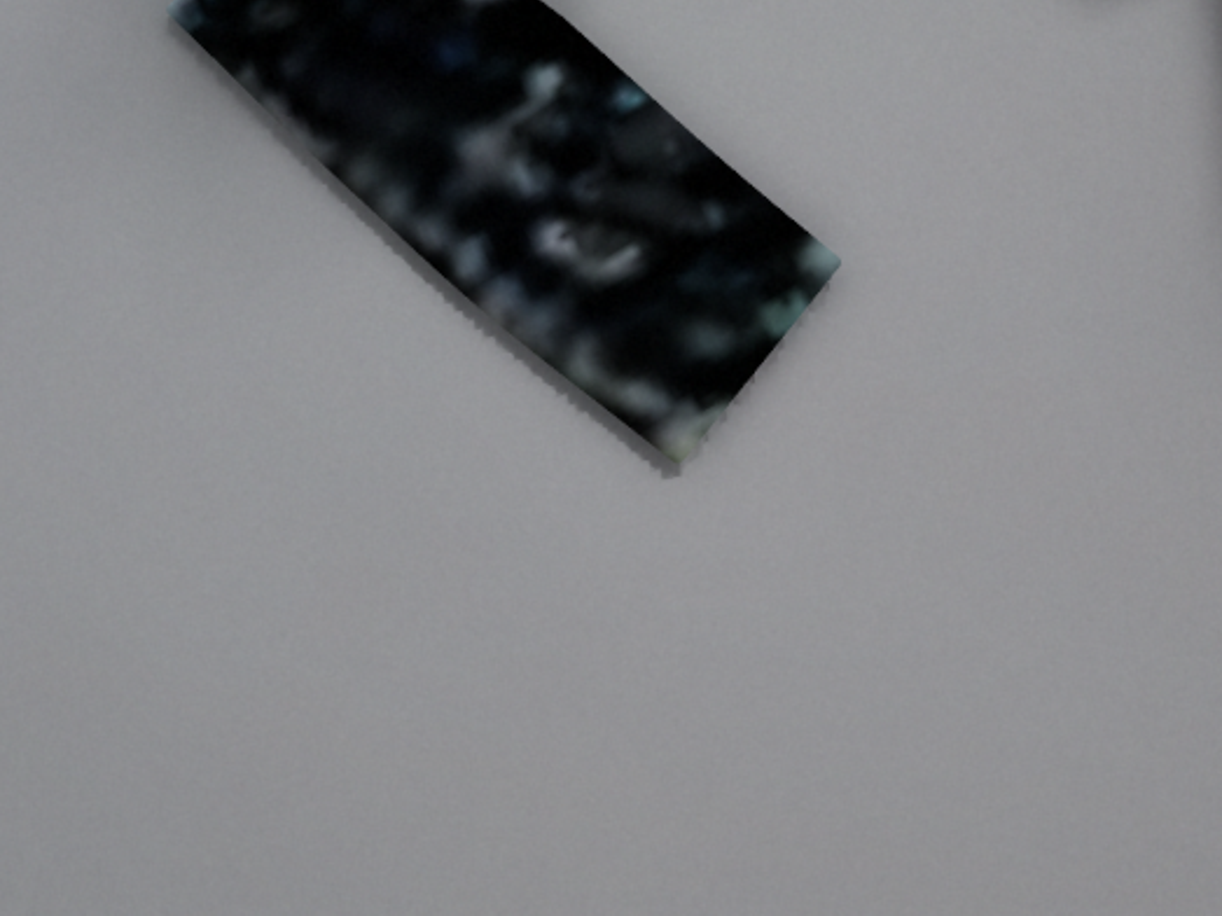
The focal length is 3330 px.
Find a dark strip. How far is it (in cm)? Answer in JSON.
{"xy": [641, 318], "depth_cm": 48.4}
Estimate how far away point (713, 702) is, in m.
0.468
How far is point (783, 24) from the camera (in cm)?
49.1
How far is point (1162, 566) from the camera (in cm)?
45.2
